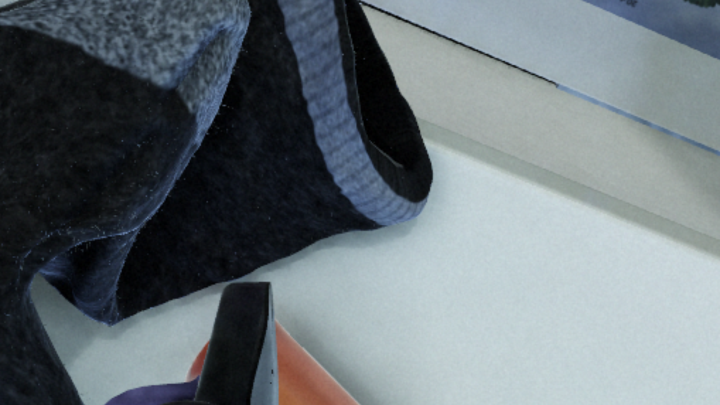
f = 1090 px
Prompt: Of pixel (545,55) and pixel (508,380), which sits deeper in the scene?
1) pixel (545,55) 2) pixel (508,380)
Response: 1

Prompt: Work out which of pixel (590,319) and pixel (427,33) is closer to the camera.
1) pixel (427,33) 2) pixel (590,319)
Response: 2

Prompt: What is the distance between pixel (113,326) and pixel (307,74), measured point to point?
1) 9 centimeters 2) 5 centimeters 3) 3 centimeters 4) 18 centimeters
Response: 1

Prompt: What is the depth value of pixel (307,74)?
1) 15 centimeters 2) 25 centimeters
Response: 2

Prompt: Distance of pixel (508,380) relative to pixel (150,343)?
1) 10 centimeters 2) 5 centimeters
Response: 1

